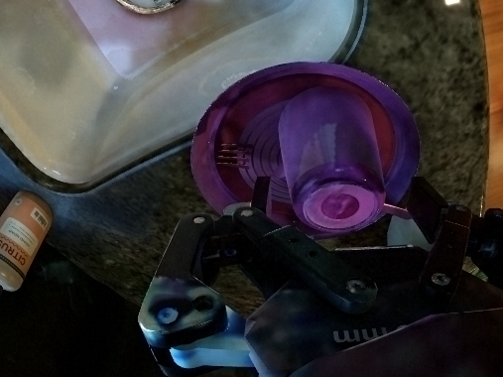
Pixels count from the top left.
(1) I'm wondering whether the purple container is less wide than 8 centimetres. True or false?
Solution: True
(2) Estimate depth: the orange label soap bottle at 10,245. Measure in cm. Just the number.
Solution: 24.2
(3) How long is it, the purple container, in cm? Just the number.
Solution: 10.0
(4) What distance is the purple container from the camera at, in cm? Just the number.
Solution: 16.0
